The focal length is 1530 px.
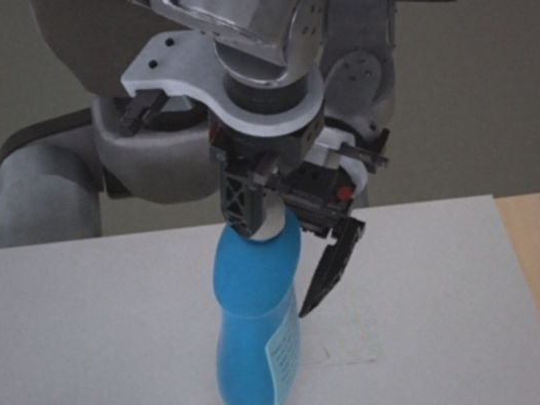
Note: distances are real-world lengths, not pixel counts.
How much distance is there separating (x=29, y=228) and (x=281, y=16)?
1.844 feet

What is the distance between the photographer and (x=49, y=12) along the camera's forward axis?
3.554ft

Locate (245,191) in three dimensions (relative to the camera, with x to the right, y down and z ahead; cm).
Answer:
(-1.4, -0.6, 90.3)

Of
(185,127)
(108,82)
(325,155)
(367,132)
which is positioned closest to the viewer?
(325,155)

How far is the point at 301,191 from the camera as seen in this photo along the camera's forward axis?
106.5cm

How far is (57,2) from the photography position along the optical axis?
1.063 m

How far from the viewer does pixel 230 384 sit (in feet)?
3.504

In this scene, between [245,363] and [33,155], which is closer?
[245,363]

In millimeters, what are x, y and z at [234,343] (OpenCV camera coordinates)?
(-24, 95, 1032)

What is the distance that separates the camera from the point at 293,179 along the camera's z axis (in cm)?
107.0

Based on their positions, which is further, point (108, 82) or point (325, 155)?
point (108, 82)

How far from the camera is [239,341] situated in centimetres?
102.8

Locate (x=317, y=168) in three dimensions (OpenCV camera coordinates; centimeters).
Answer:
(3.3, -2.4, 107.2)

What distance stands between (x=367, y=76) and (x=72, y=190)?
1.007 ft

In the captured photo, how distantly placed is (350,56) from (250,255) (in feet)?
0.663

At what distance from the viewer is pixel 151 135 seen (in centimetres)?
126.1

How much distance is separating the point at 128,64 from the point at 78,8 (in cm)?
9.0

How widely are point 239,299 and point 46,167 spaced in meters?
0.350

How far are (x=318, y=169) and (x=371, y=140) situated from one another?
57 mm

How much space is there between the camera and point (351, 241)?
107.0 cm

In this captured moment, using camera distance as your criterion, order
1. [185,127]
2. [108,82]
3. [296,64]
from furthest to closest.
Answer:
1. [185,127]
2. [108,82]
3. [296,64]

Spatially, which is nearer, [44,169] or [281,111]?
[281,111]

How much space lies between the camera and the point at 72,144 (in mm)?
1309
